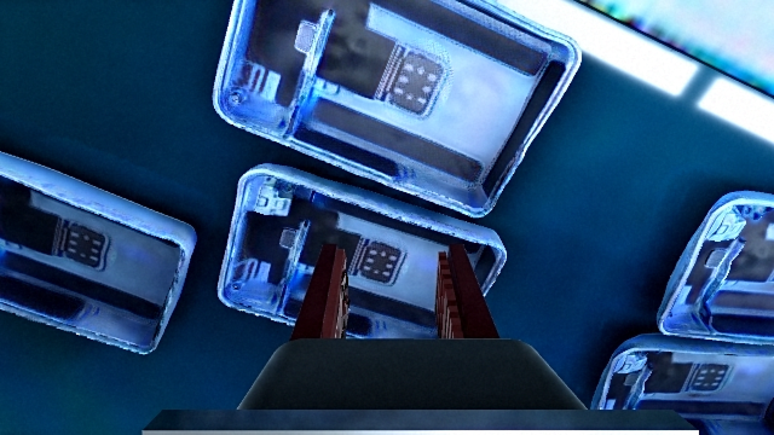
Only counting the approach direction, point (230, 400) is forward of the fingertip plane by 6 cm.
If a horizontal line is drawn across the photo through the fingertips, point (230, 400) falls below it.
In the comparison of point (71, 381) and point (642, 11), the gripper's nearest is point (642, 11).
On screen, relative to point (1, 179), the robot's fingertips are lower.
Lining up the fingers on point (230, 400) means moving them 8 cm to the left and 12 cm down.
